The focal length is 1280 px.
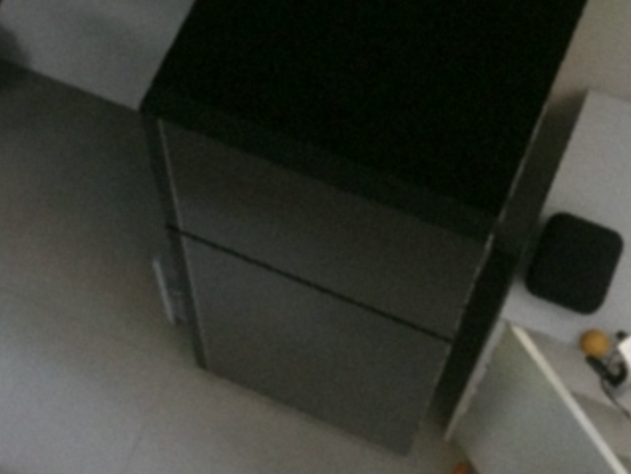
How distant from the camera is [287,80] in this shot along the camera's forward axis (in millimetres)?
2282

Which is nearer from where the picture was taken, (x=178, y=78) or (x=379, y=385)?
(x=178, y=78)

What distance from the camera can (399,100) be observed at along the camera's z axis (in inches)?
89.36

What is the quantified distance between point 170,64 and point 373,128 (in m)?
0.383

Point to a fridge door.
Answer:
(255, 347)

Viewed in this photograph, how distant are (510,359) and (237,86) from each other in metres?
0.958

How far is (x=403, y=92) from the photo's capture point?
7.467 feet

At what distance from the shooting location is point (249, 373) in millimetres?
3527

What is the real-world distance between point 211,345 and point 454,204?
4.543 feet

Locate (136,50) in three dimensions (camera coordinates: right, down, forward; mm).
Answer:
(-521, -543, 3701)

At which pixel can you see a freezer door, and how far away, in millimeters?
(202, 194), 2488 millimeters

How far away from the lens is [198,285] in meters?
3.018

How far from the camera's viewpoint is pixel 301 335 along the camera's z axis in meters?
3.030

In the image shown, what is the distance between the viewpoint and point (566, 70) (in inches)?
115.47

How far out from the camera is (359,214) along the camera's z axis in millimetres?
2269

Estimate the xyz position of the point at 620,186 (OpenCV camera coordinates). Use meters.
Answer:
(0.655, -0.110, 2.839)

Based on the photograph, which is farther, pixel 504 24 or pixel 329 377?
pixel 329 377

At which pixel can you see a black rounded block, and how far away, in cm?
(574, 255), 267.7 cm

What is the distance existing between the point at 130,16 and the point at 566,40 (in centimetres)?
156.4

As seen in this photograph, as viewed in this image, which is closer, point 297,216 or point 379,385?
point 297,216
